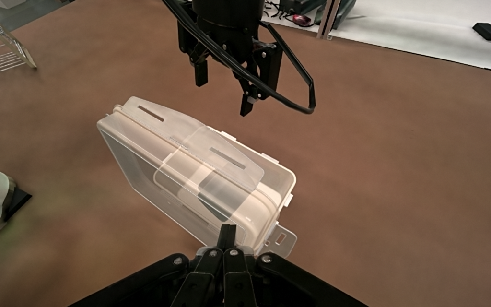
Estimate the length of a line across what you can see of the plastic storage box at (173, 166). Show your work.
True span ≈ 20.6 cm
Edge pixels: (96, 125), (278, 223)
Apparent span = √((278 - 96)² + (223 - 125)²) = 207 px
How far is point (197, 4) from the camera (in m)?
0.181
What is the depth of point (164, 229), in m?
0.386
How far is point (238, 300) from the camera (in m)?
0.072
